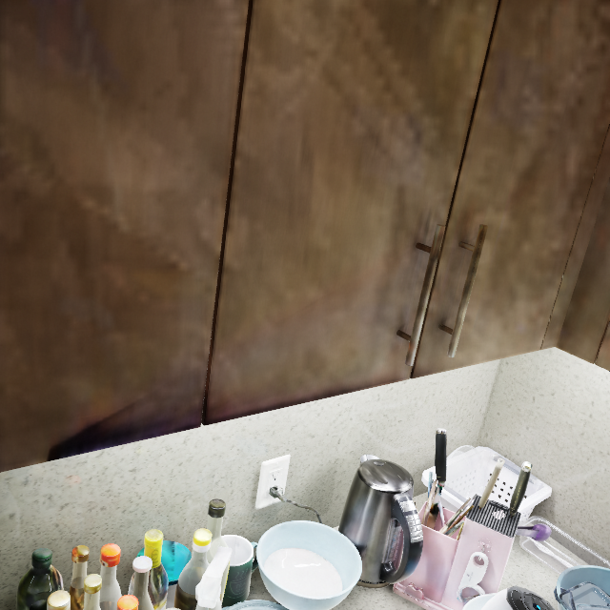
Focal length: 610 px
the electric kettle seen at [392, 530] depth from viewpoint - 1.27 metres
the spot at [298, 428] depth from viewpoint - 1.28 metres
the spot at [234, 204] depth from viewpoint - 0.64 metres
